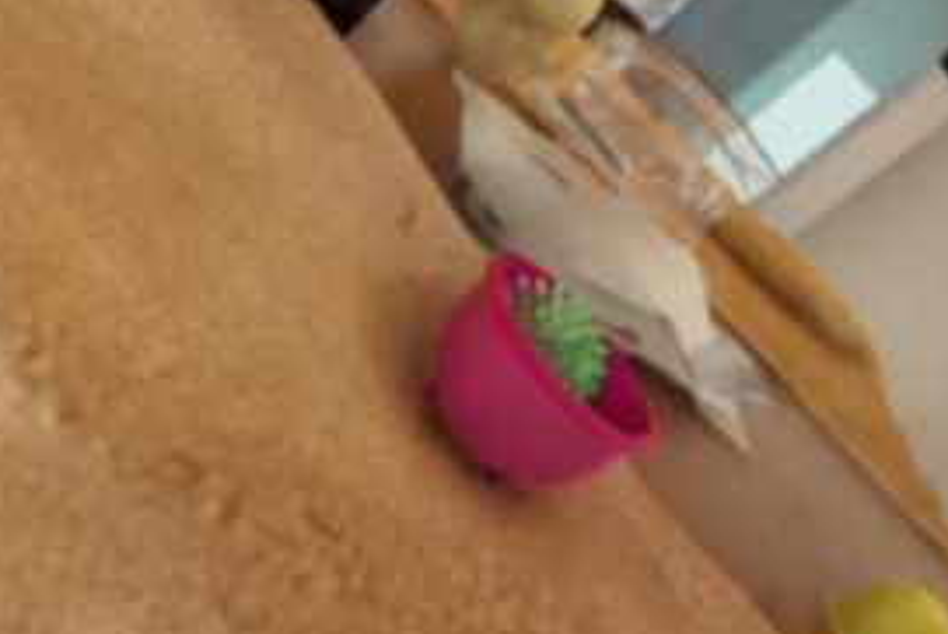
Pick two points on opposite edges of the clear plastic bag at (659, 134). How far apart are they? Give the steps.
Real span ≈ 12.9 cm
Opposite edges: (581, 56), (730, 206)
Span in the image = √((730 − 581)² + (206 − 56)²) = 211 px
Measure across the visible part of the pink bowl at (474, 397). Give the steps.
Real span ≈ 5.2 cm
Opposite edges: (462, 293), (594, 474)
Span in the image = √((594 − 462)² + (474 − 293)²) = 224 px
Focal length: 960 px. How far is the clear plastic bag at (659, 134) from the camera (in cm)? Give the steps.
Distance from the camera = focal length × real span / span in the image = 960 × 12.9 / 211 = 58.7 cm
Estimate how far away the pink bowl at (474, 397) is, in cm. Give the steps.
Distance from the camera = focal length × real span / span in the image = 960 × 5.2 / 224 = 22.3 cm
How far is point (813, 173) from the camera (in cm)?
209.7
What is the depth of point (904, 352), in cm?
213.3
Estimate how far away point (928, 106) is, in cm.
201.1
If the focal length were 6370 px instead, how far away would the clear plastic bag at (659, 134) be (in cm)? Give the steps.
Distance from the camera = focal length × real span / span in the image = 6370 × 12.9 / 211 = 389.4 cm
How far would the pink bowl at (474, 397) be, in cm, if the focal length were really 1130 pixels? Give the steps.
Distance from the camera = focal length × real span / span in the image = 1130 × 5.2 / 224 = 26.2 cm
